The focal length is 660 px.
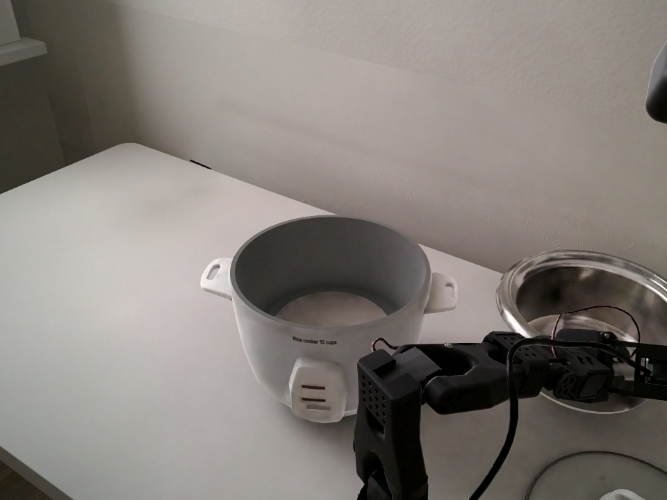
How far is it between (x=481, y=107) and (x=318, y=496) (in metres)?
0.574

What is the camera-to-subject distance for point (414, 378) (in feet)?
1.490

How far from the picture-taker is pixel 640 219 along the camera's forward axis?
34.32 inches

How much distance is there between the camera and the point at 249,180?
4.255 feet

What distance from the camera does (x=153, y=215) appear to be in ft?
3.720

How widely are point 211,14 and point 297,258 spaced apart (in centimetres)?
56.4

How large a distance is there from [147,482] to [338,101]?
0.653 meters

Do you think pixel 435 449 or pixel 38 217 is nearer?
pixel 435 449

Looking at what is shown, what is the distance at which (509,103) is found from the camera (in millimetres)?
906

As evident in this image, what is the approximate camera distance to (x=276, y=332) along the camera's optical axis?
2.109ft

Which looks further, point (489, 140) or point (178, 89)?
point (178, 89)

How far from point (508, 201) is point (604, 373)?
46.0cm

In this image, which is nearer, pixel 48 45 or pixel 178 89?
pixel 178 89

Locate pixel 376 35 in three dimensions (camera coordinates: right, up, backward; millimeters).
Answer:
(65, 321, -982)

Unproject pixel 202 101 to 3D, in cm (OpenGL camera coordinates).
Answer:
(-24.8, 28.3, -127.1)

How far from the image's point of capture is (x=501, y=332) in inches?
21.39

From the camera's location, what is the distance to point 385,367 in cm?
46.1
